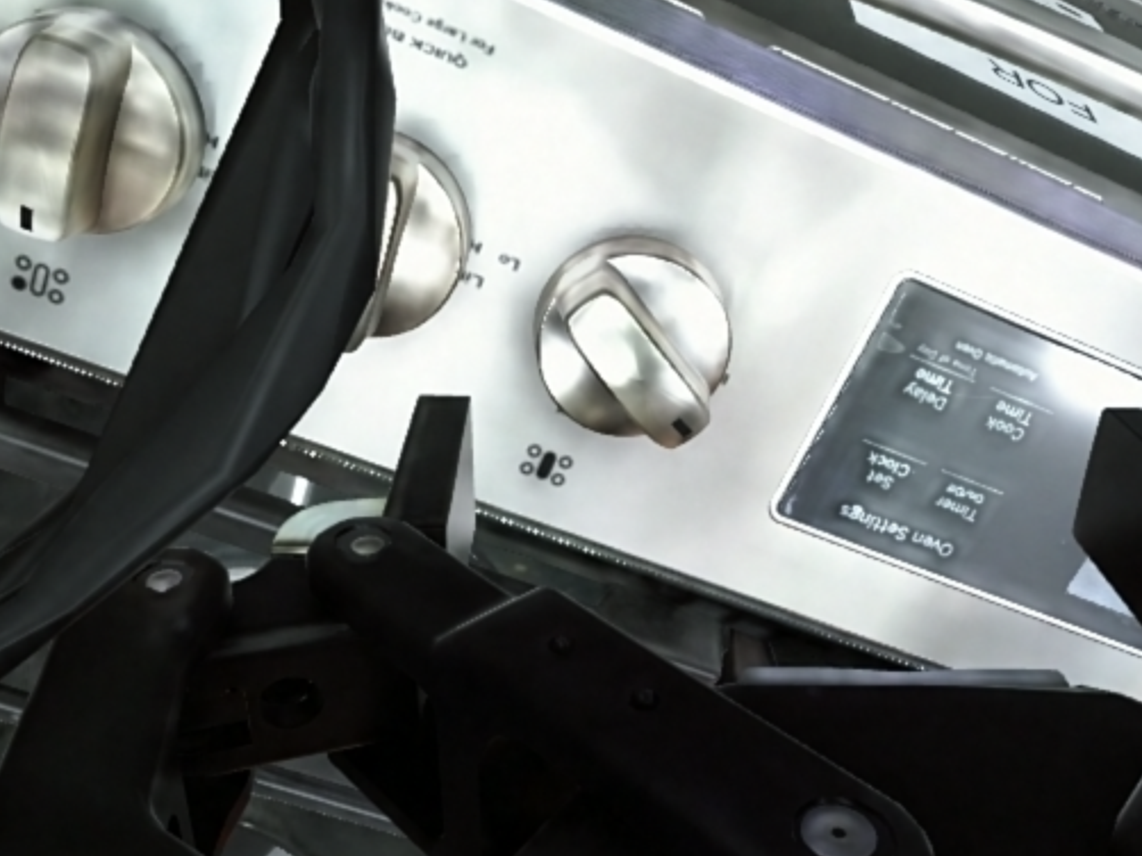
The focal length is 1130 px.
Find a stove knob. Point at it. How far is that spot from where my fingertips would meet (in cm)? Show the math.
Where the fingertips would meet: pixel (765, 425), depth ≈ 17.3 cm
Stove knob: pixel (608, 319), depth ≈ 26.1 cm
Ahead = object depth - fingertip depth = 26.1 - 17.3 = 8.8 cm
Right of the fingertips ≈ -2.3 cm
Down from the fingertips ≈ -2.5 cm
Distance = sqrt(ahead^2 + right^2 + down^2) = sqrt(8.8^2 + (-2.3)^2 + (-2.5)^2) = 9.4 cm
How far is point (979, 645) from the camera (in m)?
0.35
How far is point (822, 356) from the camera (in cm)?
30.6
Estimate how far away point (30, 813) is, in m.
0.08
